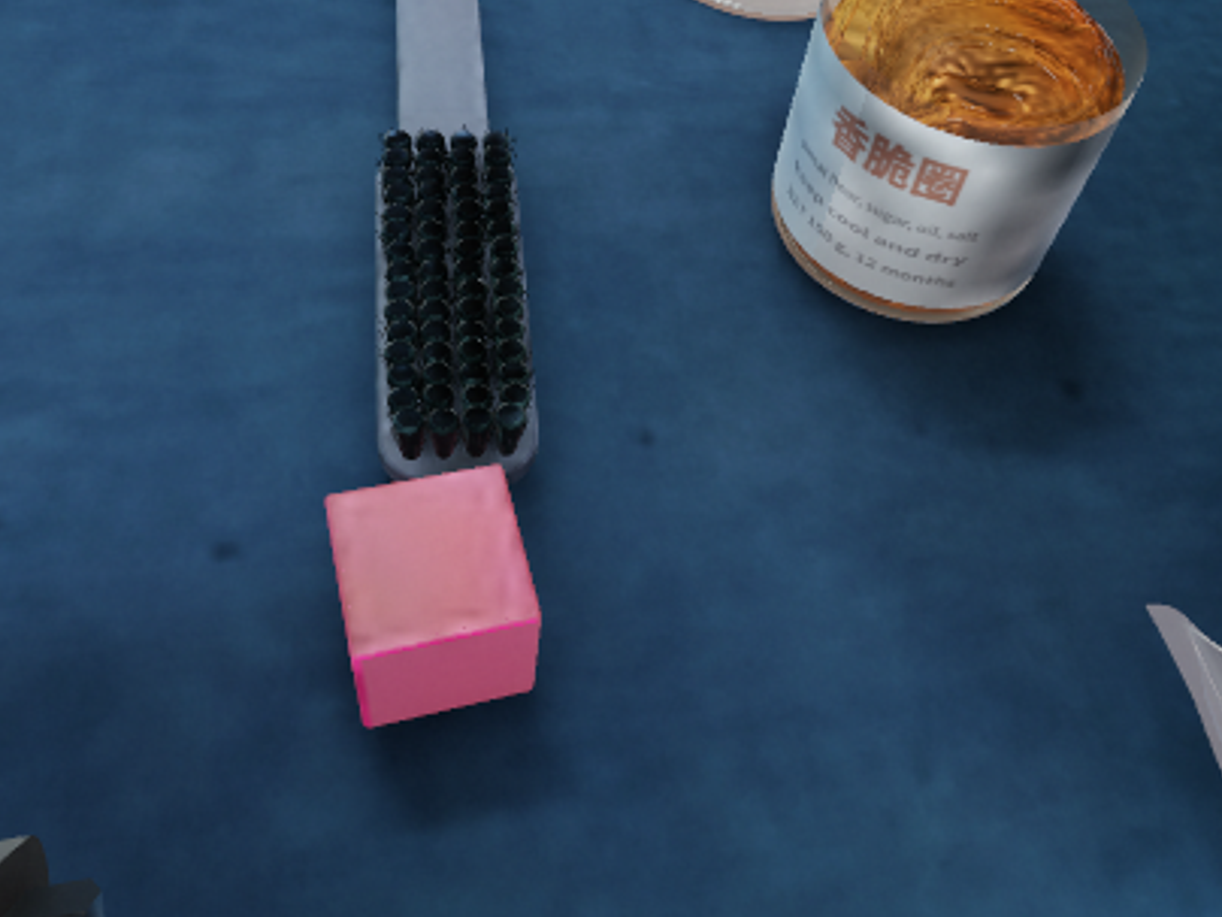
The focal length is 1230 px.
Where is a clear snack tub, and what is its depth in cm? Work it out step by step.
Location: (948, 116)
Endpoints: (807, 45), (1079, 192)
Size in pixels = sqrt((1079 - 807)**2 + (192 - 45)**2) = 309 px
Actual size ~ 7.6 cm
Depth = focal length * actual size / size in pixels = 1230 * 7.6 / 309 = 30.3 cm
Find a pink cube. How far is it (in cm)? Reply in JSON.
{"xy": [418, 655], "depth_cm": 23.1}
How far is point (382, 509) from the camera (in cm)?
24.3
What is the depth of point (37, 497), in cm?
27.6
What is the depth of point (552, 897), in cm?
23.9
